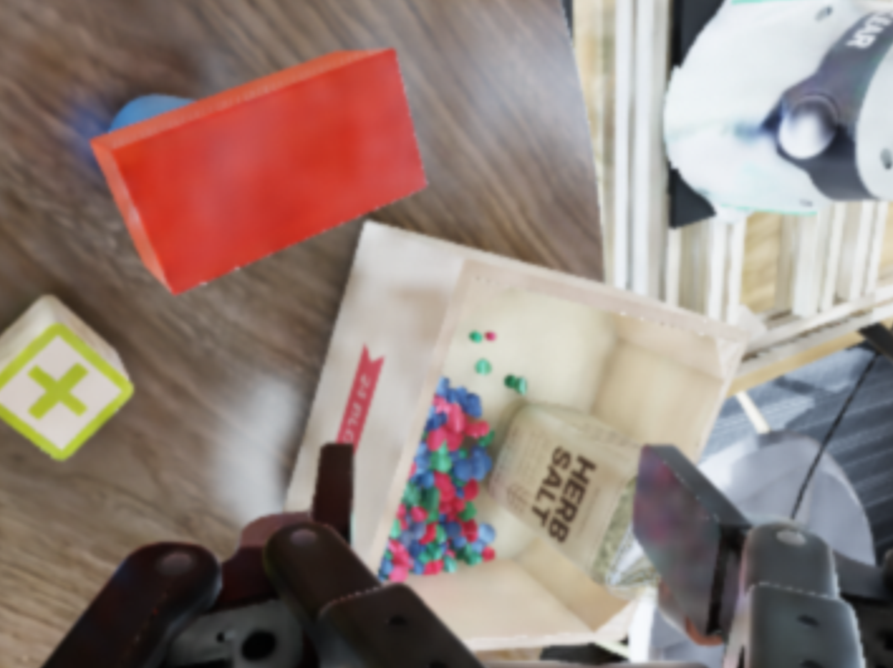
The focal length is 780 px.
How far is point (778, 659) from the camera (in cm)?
8.6
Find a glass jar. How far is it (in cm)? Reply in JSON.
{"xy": [573, 510], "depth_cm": 27.2}
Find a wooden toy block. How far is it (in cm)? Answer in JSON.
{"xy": [81, 379], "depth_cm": 21.1}
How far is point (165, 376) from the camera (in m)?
0.253
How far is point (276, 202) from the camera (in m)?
0.155
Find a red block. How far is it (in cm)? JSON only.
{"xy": [339, 157], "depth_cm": 15.8}
